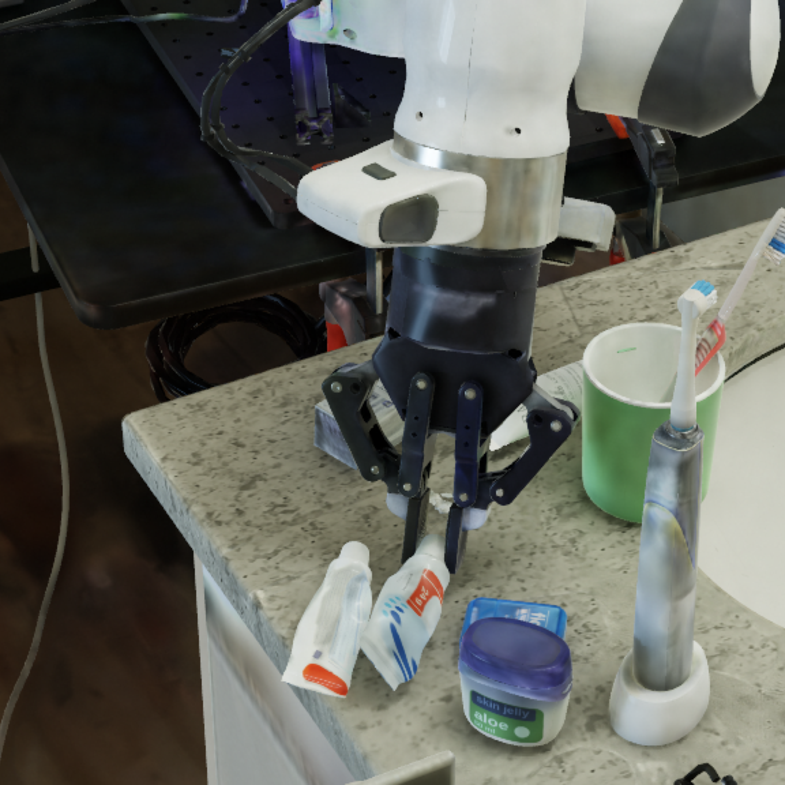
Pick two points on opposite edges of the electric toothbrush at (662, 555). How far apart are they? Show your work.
Actual span: about 2.8 cm
Edges: (639, 554), (697, 557)
Span in the image = sqrt((697 - 639)^2 + (557 - 554)^2) = 58 px
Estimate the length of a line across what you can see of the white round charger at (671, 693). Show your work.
Actual span: about 5.1 cm
Edges: (609, 702), (709, 688)
Span in the image = sqrt((709 - 609)^2 + (702 - 688)^2) = 101 px
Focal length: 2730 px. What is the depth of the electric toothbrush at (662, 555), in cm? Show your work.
Distance from the camera = focal length * actual span / span in the image = 2730 * 2.8 / 58 = 131.8 cm
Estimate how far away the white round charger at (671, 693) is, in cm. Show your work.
Distance from the camera = focal length * actual span / span in the image = 2730 * 5.1 / 101 = 137.9 cm
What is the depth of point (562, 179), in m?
1.361
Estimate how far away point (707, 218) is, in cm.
308.6
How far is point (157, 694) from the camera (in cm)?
260.9
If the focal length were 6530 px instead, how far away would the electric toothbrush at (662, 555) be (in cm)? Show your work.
Distance from the camera = focal length * actual span / span in the image = 6530 * 2.8 / 58 = 315.2 cm
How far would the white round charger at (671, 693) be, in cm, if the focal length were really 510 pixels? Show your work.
Distance from the camera = focal length * actual span / span in the image = 510 * 5.1 / 101 = 25.8 cm
